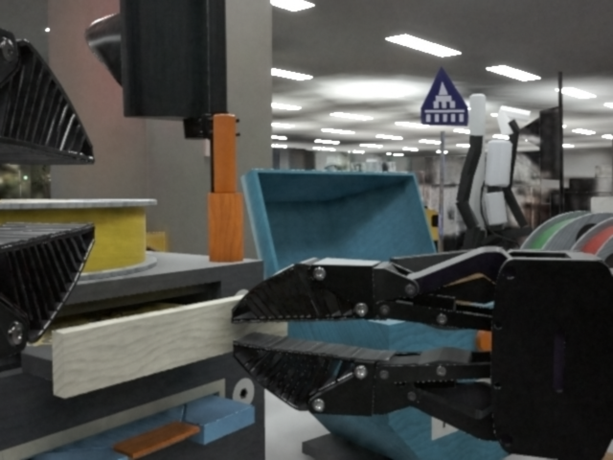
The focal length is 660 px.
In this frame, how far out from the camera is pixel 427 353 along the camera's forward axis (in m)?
0.310

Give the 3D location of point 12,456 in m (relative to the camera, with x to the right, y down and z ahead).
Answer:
(-0.133, 0.102, 0.297)

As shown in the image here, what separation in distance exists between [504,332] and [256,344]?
0.384 feet

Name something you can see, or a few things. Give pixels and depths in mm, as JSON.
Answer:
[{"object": "pin", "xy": [224, 129], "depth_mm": 417}]

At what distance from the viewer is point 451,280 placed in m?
0.289

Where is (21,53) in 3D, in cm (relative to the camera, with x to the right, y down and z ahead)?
(-6.9, -4.3, 15.9)

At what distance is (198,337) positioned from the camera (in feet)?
1.031

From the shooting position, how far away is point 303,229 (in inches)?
25.02

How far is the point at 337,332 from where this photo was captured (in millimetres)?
456

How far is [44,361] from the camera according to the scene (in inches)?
10.66

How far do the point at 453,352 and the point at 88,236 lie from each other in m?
0.180

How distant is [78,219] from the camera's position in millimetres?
338

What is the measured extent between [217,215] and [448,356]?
0.183 metres

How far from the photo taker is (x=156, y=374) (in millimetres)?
362

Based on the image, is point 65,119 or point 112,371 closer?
point 65,119

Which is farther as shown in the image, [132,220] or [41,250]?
[132,220]

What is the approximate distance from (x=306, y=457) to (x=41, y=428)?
25.5cm

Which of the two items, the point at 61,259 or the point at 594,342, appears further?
the point at 594,342
